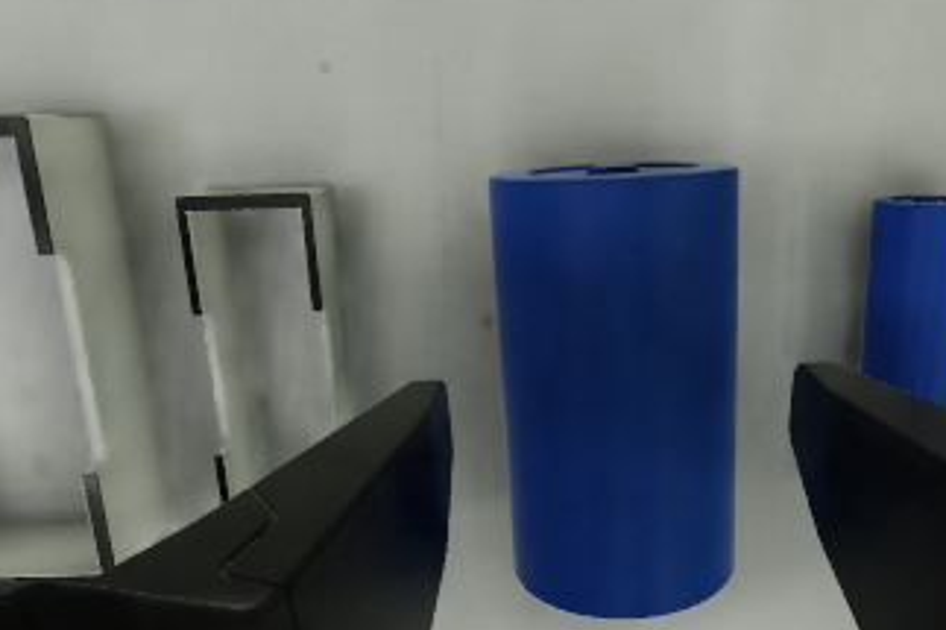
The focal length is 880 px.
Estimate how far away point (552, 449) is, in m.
0.113
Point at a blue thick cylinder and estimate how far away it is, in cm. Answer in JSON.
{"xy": [628, 317], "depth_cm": 10.5}
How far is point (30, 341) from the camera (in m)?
0.138
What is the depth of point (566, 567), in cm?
11.7
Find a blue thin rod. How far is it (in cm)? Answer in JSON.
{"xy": [935, 259], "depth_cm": 12.2}
